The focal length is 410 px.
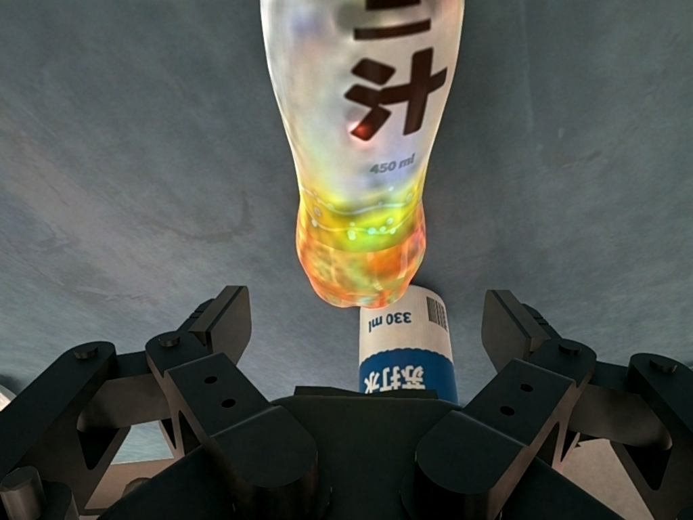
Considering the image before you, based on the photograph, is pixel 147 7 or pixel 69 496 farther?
pixel 147 7

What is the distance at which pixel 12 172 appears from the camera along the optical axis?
23.2 centimetres

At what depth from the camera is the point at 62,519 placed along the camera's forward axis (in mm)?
66

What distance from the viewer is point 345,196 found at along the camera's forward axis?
0.520 feet

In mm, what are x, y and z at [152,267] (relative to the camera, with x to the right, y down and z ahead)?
(-140, 6, 294)

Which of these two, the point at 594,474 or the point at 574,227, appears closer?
the point at 574,227

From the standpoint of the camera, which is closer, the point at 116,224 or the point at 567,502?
the point at 567,502

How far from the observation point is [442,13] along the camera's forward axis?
11.5 cm

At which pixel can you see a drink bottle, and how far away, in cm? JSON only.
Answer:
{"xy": [377, 78], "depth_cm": 11.8}

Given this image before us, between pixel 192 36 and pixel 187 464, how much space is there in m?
0.17

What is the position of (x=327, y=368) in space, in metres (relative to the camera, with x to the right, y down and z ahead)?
(-0.019, 0.109, 0.406)

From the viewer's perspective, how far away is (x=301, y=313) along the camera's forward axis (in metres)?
0.33

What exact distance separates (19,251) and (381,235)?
0.880 feet

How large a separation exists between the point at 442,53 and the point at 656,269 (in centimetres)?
24.5

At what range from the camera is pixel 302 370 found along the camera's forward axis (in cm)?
41.2

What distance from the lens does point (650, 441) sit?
0.09 metres

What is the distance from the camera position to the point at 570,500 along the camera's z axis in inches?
2.43

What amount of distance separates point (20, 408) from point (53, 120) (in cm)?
18.1
